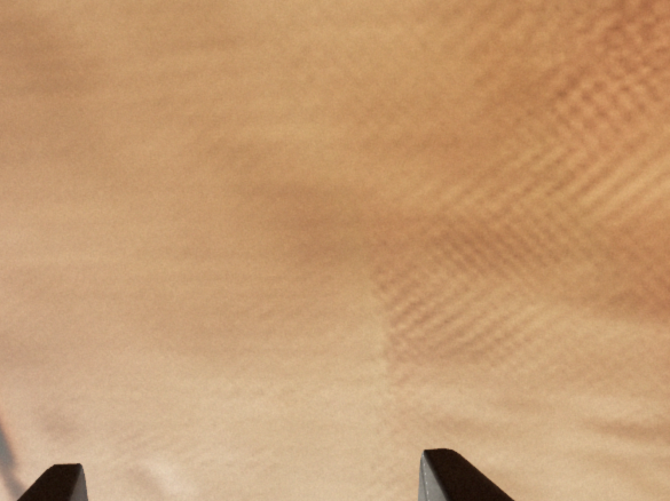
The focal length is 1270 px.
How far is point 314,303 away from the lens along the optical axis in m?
0.15

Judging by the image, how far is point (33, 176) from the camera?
15.1 centimetres

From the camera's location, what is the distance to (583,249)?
13.8cm

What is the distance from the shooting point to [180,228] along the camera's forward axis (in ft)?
0.49

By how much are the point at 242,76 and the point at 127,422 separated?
0.06 m

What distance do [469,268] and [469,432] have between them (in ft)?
0.08

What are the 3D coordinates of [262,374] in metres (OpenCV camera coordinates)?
(-0.009, 0.016, 0.160)

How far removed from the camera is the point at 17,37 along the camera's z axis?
5.52 inches

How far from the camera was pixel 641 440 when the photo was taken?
15.1 cm

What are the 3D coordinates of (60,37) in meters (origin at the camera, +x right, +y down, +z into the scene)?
(-0.030, -0.023, 0.139)

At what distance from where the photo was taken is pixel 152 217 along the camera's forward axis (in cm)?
15.0

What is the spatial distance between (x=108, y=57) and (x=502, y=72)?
4.3cm

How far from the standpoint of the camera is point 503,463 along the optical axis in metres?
0.16

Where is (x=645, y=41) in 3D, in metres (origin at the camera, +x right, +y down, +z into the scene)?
(0.029, -0.020, 0.124)

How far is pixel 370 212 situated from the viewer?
14.2cm
